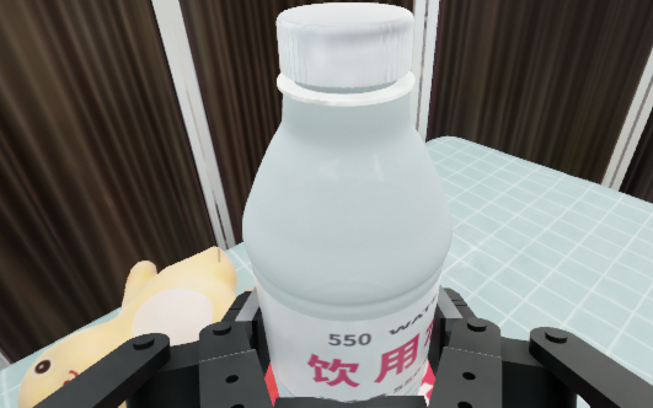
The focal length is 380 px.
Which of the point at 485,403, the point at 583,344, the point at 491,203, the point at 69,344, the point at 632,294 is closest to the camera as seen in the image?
the point at 485,403

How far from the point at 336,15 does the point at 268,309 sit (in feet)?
0.251

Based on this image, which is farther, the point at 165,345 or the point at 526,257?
the point at 526,257

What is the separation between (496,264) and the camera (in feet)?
1.741

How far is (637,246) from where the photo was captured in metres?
0.546

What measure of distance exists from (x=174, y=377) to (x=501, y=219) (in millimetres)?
605

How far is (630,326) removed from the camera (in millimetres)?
439

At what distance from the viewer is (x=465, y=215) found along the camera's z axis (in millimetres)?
623

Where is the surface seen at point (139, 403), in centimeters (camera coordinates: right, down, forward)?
(-4.6, 4.9, 9.7)

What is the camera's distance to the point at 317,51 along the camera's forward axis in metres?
0.072

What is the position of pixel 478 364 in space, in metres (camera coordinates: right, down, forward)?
(0.031, 0.033, 0.078)

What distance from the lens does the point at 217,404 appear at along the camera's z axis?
70 mm

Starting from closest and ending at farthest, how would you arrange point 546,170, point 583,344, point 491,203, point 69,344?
point 583,344
point 69,344
point 491,203
point 546,170

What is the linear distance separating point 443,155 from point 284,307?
0.746 meters

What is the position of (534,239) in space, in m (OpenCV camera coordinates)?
(0.316, 0.053, 0.569)

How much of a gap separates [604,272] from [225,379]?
0.591 metres

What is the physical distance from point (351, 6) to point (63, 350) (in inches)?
15.12

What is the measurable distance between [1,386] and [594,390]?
54.3 centimetres

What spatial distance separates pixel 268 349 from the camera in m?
0.128

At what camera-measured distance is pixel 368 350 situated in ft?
0.334

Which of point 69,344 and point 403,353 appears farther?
point 69,344

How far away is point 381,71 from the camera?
75 mm

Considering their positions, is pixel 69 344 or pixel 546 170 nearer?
pixel 69 344
